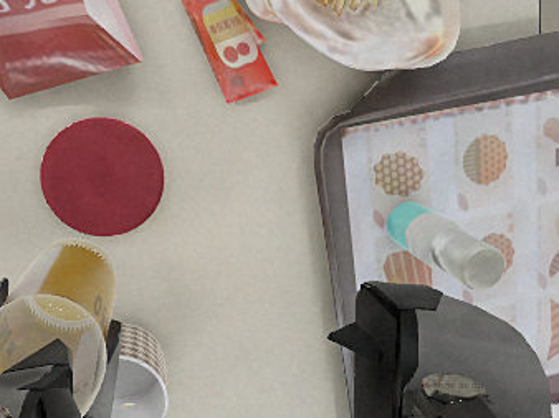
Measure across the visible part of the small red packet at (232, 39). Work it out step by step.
True size ≈ 4.2 cm
Edge pixels: (203, 52), (256, 29)
Apparent size = √((256 − 203)² + (52 − 29)²) = 58 px
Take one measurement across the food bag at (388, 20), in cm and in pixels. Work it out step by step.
True size ≈ 13.2 cm
Edge pixels: (266, 20), (459, 20)
Apparent size = 459 − 266 = 193 px
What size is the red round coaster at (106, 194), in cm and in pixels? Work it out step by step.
True size ≈ 9.2 cm
Edge pixels: (40, 176), (165, 176)
Apparent size = 165 − 40 = 125 px
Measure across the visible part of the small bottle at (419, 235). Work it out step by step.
True size ≈ 3.5 cm
Edge pixels: (408, 252), (436, 213)
Apparent size = √((436 − 408)² + (252 − 213)²) = 48 px
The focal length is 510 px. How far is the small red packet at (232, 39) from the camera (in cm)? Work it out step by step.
Depth = focal length × true size ÷ apparent size = 510 × 4.2 ÷ 58 = 36.9 cm
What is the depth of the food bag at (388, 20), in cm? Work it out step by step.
Depth = focal length × true size ÷ apparent size = 510 × 13.2 ÷ 193 = 34.9 cm
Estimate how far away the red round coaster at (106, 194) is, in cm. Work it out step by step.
Depth = focal length × true size ÷ apparent size = 510 × 9.2 ÷ 125 = 37.5 cm
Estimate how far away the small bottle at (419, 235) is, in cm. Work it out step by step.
Depth = focal length × true size ÷ apparent size = 510 × 3.5 ÷ 48 = 37.2 cm
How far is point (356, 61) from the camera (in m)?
0.339
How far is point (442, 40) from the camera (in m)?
0.326
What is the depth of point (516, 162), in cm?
42.2
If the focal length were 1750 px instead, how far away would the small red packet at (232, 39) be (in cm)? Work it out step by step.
Depth = focal length × true size ÷ apparent size = 1750 × 4.2 ÷ 58 = 126.7 cm
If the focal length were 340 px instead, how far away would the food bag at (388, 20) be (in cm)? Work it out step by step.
Depth = focal length × true size ÷ apparent size = 340 × 13.2 ÷ 193 = 23.3 cm
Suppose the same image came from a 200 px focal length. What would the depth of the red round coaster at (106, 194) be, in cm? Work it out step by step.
Depth = focal length × true size ÷ apparent size = 200 × 9.2 ÷ 125 = 14.7 cm
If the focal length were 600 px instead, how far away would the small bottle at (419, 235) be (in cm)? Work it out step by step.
Depth = focal length × true size ÷ apparent size = 600 × 3.5 ÷ 48 = 43.8 cm
